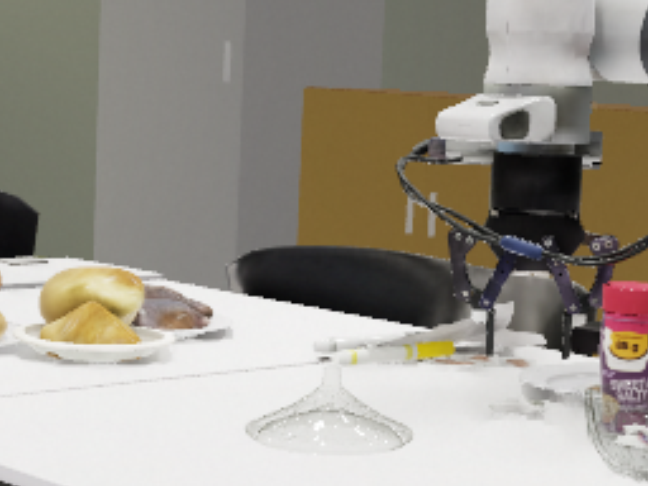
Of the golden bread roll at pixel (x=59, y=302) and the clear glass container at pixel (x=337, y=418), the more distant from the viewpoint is the golden bread roll.
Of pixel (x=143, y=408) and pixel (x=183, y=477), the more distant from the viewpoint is pixel (x=143, y=408).
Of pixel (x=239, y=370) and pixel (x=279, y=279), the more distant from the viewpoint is pixel (x=279, y=279).
